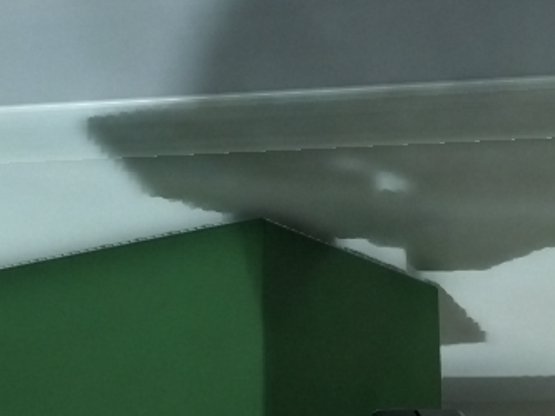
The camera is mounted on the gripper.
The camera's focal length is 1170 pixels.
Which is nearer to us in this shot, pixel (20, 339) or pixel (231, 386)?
pixel (231, 386)
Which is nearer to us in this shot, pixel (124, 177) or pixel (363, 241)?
pixel (124, 177)
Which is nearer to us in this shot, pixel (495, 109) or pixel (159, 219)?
pixel (495, 109)
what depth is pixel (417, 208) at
17.9 centimetres
